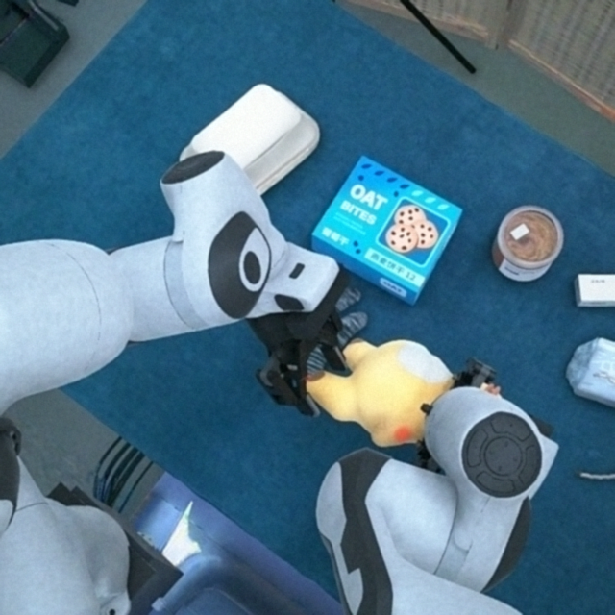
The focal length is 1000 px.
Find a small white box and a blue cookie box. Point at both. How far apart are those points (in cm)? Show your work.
Small white box: at (592, 290), depth ~ 136.5 cm
Blue cookie box: at (405, 237), depth ~ 135.7 cm
Offset across the image ~ 26.5 cm
Depth offset = 136.5 - 135.7 = 0.8 cm
Straight-line distance = sqrt(offset across the image**2 + depth offset**2) = sqrt(26.5**2 + 0.8**2) = 26.5 cm
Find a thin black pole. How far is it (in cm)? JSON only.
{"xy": [410, 9], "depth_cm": 224.1}
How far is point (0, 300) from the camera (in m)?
0.646
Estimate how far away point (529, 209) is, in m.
1.359
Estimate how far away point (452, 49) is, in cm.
235.0
